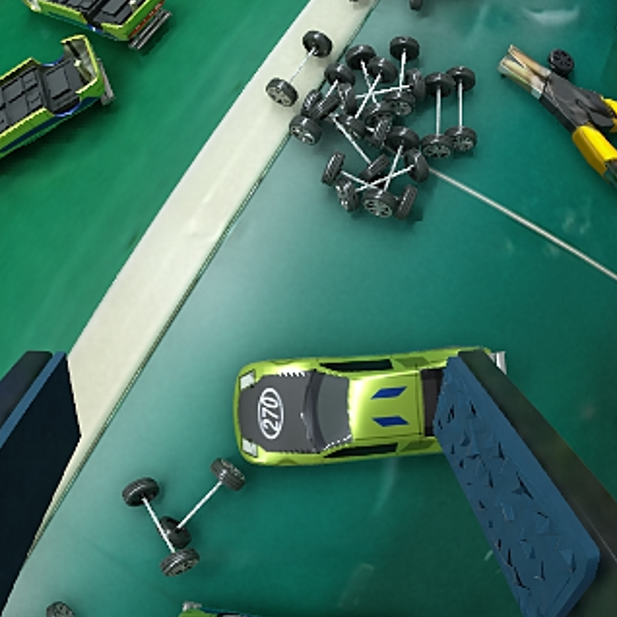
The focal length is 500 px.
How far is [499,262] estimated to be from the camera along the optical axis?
0.283 metres

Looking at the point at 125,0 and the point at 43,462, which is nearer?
the point at 43,462

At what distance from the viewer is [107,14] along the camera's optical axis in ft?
0.985

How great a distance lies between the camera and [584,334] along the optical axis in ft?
0.902

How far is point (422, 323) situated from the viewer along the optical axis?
0.277m

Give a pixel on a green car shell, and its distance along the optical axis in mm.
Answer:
[129, 2], 302 mm

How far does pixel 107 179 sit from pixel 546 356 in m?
0.295

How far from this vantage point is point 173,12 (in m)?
0.327

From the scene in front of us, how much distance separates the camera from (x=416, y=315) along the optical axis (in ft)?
0.913

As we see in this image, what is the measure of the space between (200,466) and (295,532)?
0.064m

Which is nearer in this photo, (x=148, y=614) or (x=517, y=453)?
(x=517, y=453)

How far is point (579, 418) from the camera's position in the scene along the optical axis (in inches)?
10.50

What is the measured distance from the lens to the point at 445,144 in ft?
0.900

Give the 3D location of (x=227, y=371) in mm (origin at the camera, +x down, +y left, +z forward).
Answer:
(35, 44, 273)

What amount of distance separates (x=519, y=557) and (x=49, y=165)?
347 mm

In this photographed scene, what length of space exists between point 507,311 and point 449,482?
10.1 cm

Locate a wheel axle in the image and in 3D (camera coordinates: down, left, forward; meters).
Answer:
(375, 206), at (-0.055, -0.037, 0.272)

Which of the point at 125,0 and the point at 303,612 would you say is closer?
the point at 303,612

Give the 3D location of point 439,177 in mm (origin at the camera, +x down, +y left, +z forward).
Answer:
(-78, -81, 292)
